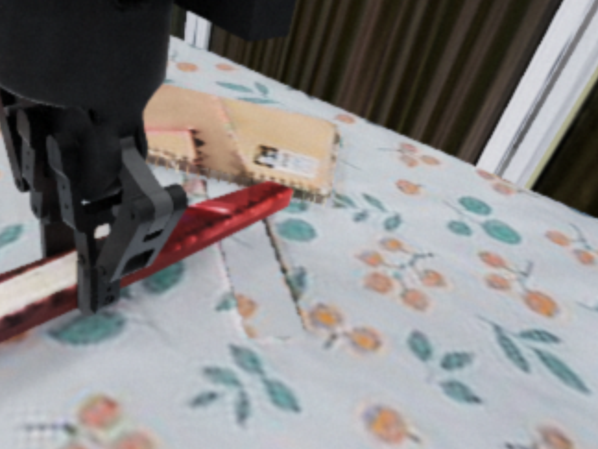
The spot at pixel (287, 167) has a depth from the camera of 0.485 m.
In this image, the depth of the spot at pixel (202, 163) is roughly 0.457 m.
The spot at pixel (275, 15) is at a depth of 0.232 m.
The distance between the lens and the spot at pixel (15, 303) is 0.250 m.
